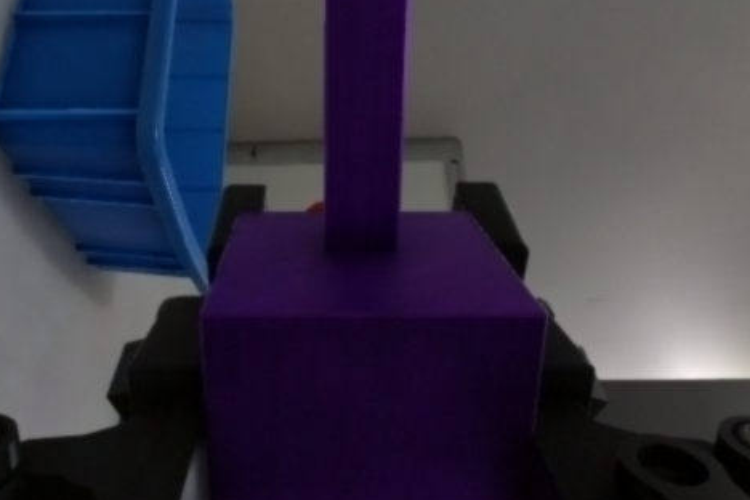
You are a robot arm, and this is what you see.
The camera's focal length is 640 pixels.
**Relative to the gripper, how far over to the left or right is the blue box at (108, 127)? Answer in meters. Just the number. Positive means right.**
-0.088

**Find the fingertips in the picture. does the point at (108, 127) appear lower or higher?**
higher

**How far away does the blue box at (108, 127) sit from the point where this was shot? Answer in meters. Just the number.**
0.259

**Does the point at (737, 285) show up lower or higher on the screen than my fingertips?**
higher

